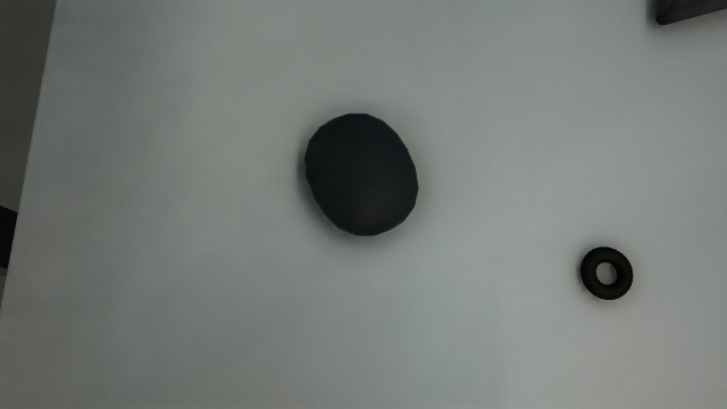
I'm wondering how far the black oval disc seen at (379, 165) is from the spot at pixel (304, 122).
approx 5.6 cm
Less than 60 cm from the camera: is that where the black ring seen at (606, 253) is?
yes
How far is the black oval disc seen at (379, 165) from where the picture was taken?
Its depth is about 27.8 cm.
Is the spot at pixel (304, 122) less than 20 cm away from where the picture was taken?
no
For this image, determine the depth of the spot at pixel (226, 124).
I'd say 31.3 cm.
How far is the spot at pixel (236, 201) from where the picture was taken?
I'd say 30.4 cm.
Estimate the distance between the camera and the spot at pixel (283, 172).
It's about 30.7 cm away.
